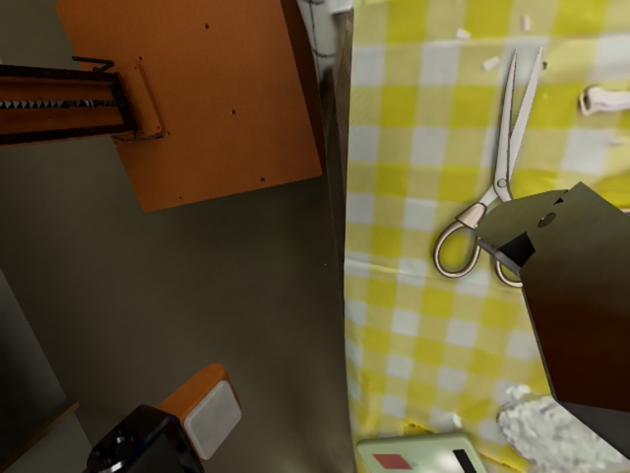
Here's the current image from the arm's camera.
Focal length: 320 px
In the real scene, pixel <496, 379> and the scissors at pixel <501, 174> are separated by 22.4 centimetres, point to point.
Pixel <31, 43> and pixel <542, 95> are 184.7 centimetres apart.
The distance from the camera to the scissors at pixel <501, 174> is 26.6 centimetres.
Pixel <542, 95> sits 24.4 centimetres from the camera.
